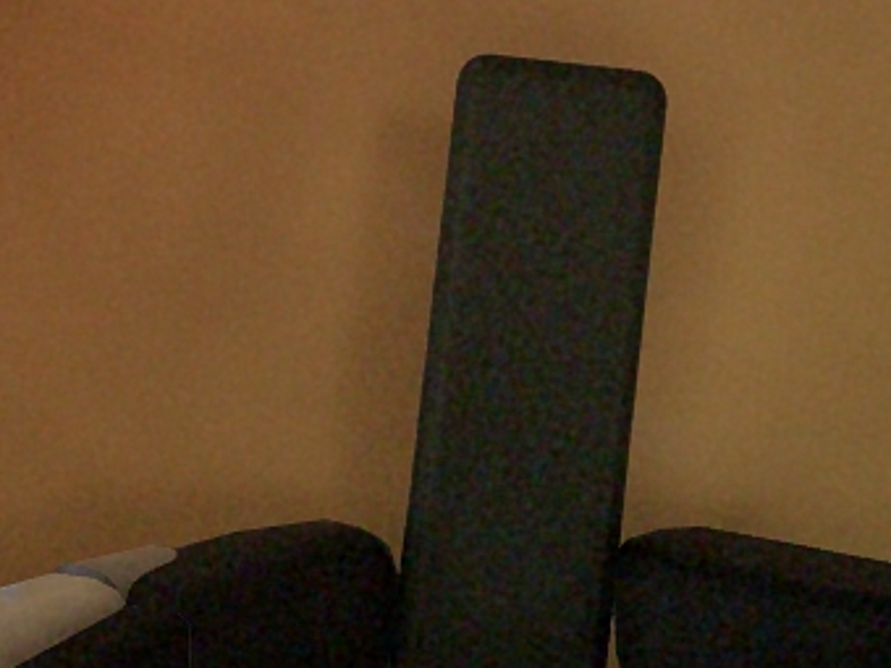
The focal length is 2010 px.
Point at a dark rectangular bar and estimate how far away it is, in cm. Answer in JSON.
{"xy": [551, 265], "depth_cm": 18.5}
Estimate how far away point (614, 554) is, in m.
0.185
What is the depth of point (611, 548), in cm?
18.4
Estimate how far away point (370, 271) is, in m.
0.244
